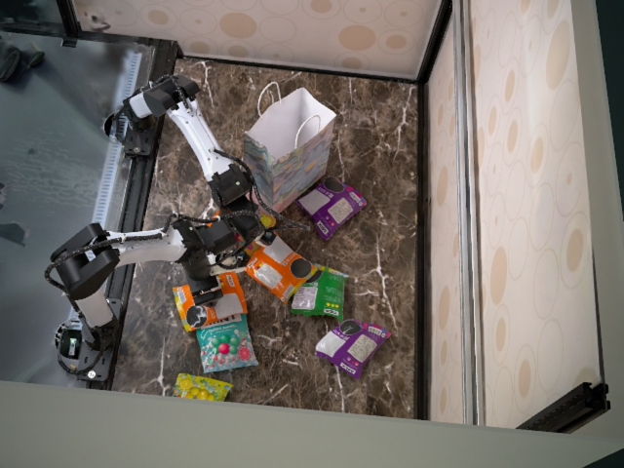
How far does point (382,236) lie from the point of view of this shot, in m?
2.01
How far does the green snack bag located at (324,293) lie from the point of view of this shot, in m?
1.87
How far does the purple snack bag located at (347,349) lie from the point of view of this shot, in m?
1.82
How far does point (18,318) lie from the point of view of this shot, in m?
1.83
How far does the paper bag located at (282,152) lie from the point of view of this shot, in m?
2.05
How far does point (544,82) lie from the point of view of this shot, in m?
1.24
